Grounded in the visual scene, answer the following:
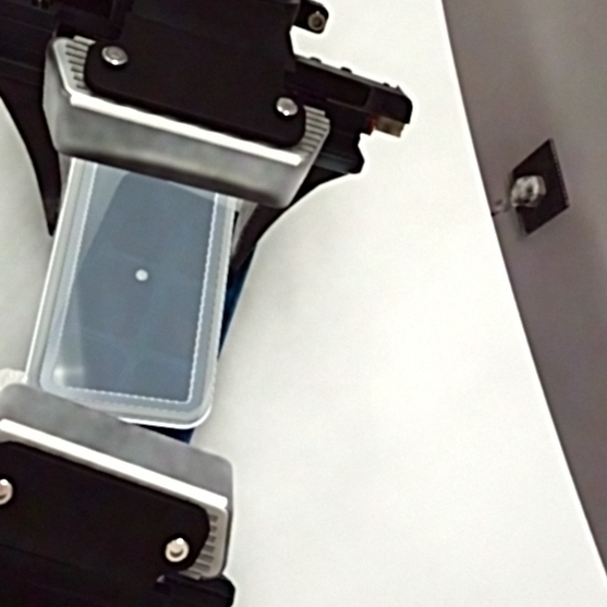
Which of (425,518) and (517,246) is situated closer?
(425,518)

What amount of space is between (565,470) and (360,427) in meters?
0.121

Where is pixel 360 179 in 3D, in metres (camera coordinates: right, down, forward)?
(0.032, -0.068, 0.413)

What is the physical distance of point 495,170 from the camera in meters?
0.941

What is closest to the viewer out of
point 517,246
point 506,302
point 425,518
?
point 425,518

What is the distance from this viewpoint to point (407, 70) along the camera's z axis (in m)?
0.452

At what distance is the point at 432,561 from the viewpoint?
35.2 cm

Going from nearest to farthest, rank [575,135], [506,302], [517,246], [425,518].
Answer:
[425,518] < [506,302] < [575,135] < [517,246]

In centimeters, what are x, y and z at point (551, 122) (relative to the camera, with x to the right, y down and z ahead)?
(28.3, -20.6, 83.7)

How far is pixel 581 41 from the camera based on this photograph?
2.594ft

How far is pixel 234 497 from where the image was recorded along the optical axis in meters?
0.332

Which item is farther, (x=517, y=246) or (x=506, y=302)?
(x=517, y=246)

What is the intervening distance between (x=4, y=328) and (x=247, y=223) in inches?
4.31

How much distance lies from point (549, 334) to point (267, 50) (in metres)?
0.702

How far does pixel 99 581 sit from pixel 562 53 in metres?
0.791

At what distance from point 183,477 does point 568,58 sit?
761 millimetres

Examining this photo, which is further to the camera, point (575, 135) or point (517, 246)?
point (517, 246)

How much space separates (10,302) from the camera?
330mm

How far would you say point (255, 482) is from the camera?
338 mm

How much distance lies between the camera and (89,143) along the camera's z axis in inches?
8.01

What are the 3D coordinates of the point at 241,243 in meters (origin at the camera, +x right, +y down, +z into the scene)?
(-0.025, -0.025, 0.319)

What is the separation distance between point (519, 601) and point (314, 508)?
4.53 inches

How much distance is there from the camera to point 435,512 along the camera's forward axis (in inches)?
14.22
